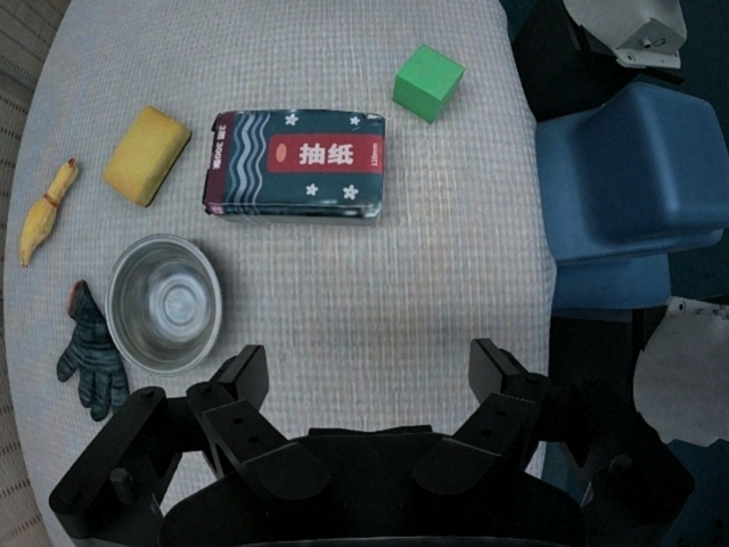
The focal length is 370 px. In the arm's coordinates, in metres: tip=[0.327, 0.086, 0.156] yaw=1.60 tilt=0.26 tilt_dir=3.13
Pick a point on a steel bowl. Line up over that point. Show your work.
Steel bowl: pixel (164, 299)
Going straight down, the gripper lands at: (364, 325)
Error right in the picture ≈ -0.207 m
Error up in the picture ≈ 0.028 m
Picture right, in the arm's axes = (cos(yaw), sin(yaw)) = (cos(1.60), sin(1.60)) = (-0.029, 1.000)
Picture up, in the arm's axes = (-sin(yaw), cos(yaw)) = (-1.000, -0.029)
Move = error right · picture right + error up · picture up = -0.207 · (-0.029, 1.000) + 0.028 · (-1.000, -0.029) = (-0.022, -0.208) m
Goal = tip + move = (0.327, 0.086) + (-0.022, -0.208) = (0.305, -0.122) m
Length of the move = √((-0.022)² + (-0.208)²) = 0.209 m
Lined up already (within 0.02 m)? 0.209 ≥ 0.02, so no
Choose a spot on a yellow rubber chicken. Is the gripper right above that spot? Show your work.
Yellow rubber chicken: pixel (32, 230)
Going straight down, the gripper lands at: (364, 325)
Error right in the picture ≈ -0.406 m
Error up in the picture ≈ 0.111 m
Picture right, in the arm's axes = (cos(yaw), sin(yaw)) = (cos(1.60), sin(1.60)) = (-0.029, 1.000)
Picture up, in the arm's axes = (-sin(yaw), cos(yaw)) = (-1.000, -0.029)
Move = error right · picture right + error up · picture up = -0.406 · (-0.029, 1.000) + 0.111 · (-1.000, -0.029) = (-0.099, -0.409) m
Goal = tip + move = (0.327, 0.086) + (-0.099, -0.409) = (0.228, -0.323) m
Length of the move = √((-0.099)² + (-0.409)²) = 0.421 m
Lined up (within 0.02 m)? 0.421 ≥ 0.02, so no
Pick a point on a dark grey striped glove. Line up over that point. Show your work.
Dark grey striped glove: pixel (104, 354)
Going straight down, the gripper lands at: (364, 325)
Error right in the picture ≈ -0.288 m
Error up in the picture ≈ -0.034 m
Picture right, in the arm's axes = (cos(yaw), sin(yaw)) = (cos(1.60), sin(1.60)) = (-0.029, 1.000)
Picture up, in the arm's axes = (-sin(yaw), cos(yaw)) = (-1.000, -0.029)
Move = error right · picture right + error up · picture up = -0.288 · (-0.029, 1.000) + (-0.034) · (-1.000, -0.029) = (0.042, -0.287) m
Goal = tip + move = (0.327, 0.086) + (0.042, -0.287) = (0.369, -0.201) m
Length of the move = √(0.042² + (-0.287)²) = 0.290 m
Lined up already (within 0.02 m)? 0.290 ≥ 0.02, so no
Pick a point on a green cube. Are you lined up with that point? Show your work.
Green cube: pixel (425, 79)
Going straight down, the gripper lands at: (364, 325)
Error right in the picture ≈ 0.063 m
Error up in the picture ≈ 0.227 m
Picture right, in the arm's axes = (cos(yaw), sin(yaw)) = (cos(1.60), sin(1.60)) = (-0.029, 1.000)
Picture up, in the arm's axes = (-sin(yaw), cos(yaw)) = (-1.000, -0.029)
Move = error right · picture right + error up · picture up = 0.063 · (-0.029, 1.000) + 0.227 · (-1.000, -0.029) = (-0.229, 0.056) m
Goal = tip + move = (0.327, 0.086) + (-0.229, 0.056) = (0.098, 0.142) m
Length of the move = √((-0.229)² + 0.056²) = 0.236 m
Lined up (within 0.02 m)? 0.236 ≥ 0.02, so no
